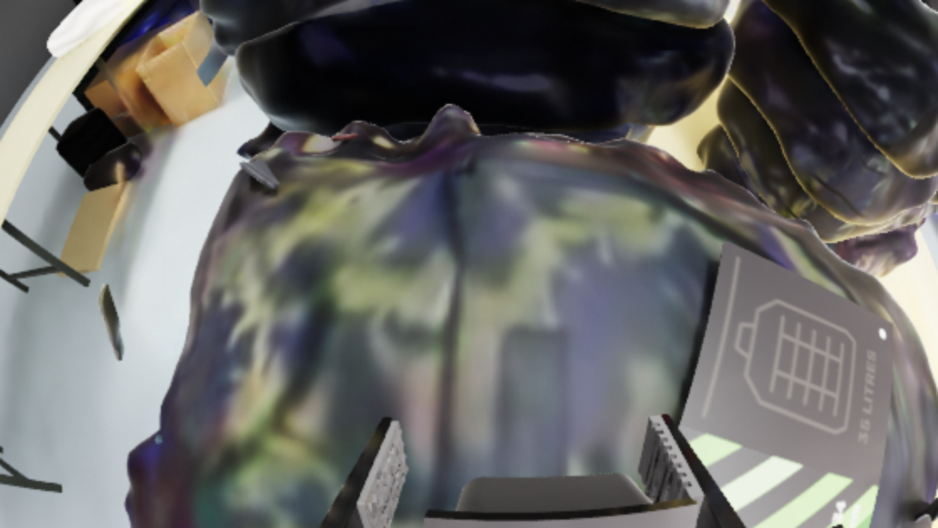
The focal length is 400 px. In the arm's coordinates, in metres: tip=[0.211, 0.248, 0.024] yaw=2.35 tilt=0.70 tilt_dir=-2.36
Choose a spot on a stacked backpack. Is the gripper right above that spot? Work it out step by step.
Stacked backpack: pixel (912, 123)
Spot straight below the gripper: (523, 450)
Gap right in the image ≈ 0.380 m
Gap up in the image ≈ 0.227 m
Image right, in the arm's axes = (cos(yaw), sin(yaw)) = (cos(2.35), sin(2.35)) = (-0.703, 0.711)
Image up, in the arm's axes = (-sin(yaw), cos(yaw)) = (-0.711, -0.703)
Move = gap right × image right + gap up × image up = 0.380 × (-0.703, 0.711) + 0.227 × (-0.711, -0.703) = (-0.429, 0.111) m
Goal = tip + move = (0.211, 0.248) + (-0.429, 0.111) = (-0.218, 0.359) m
Length of the move = √((-0.429)² + 0.111²) = 0.443 m
Lined up (within 0.02 m)? 0.443 ≥ 0.02, so no
